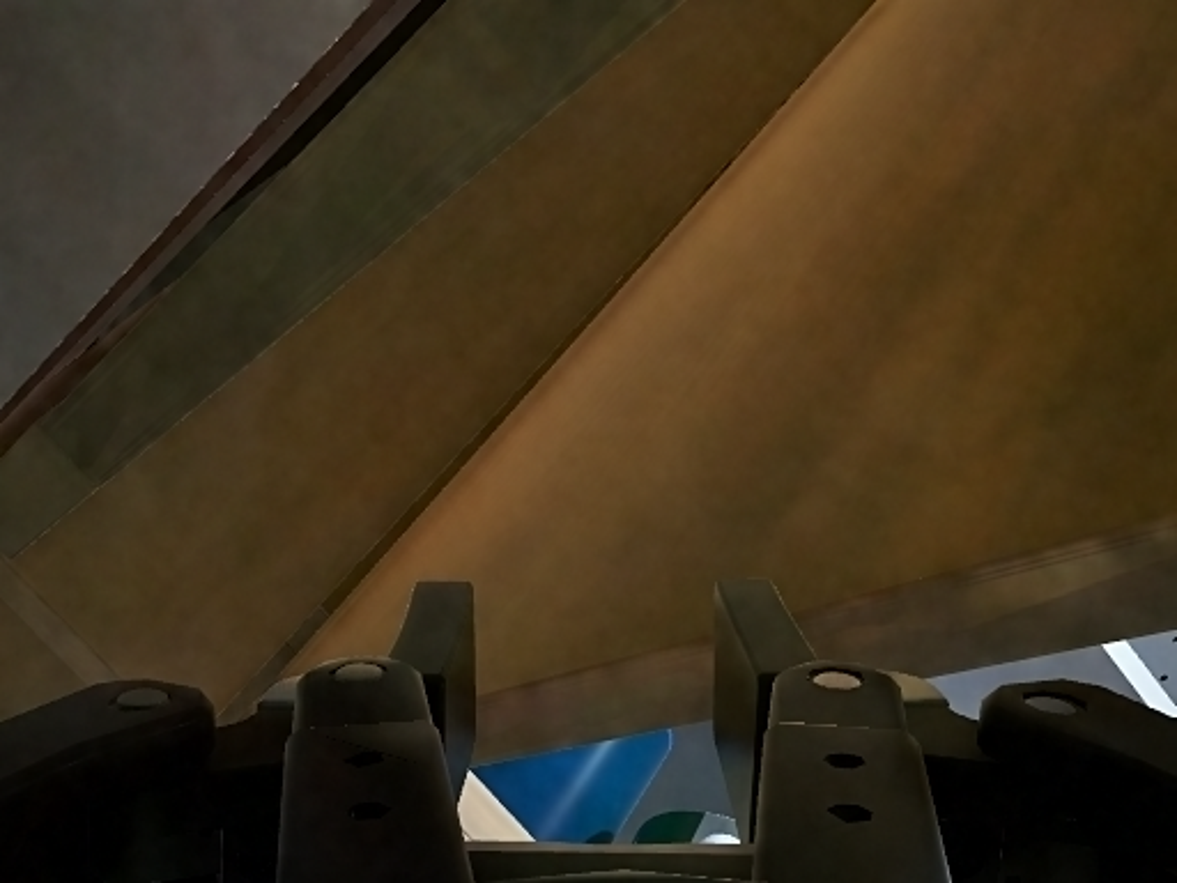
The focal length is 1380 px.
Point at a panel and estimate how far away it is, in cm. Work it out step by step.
Location: (313, 237)
Edges: (306, 147), (390, 248)
Apparent size = √((390 - 306)² + (248 - 147)²) = 131 px
Physical size ≈ 1.9 cm
Depth = focal length × physical size / apparent size = 1380 × 1.9 / 131 = 20.0 cm
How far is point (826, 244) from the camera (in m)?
0.384
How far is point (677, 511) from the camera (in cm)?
28.9
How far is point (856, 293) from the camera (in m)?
0.328
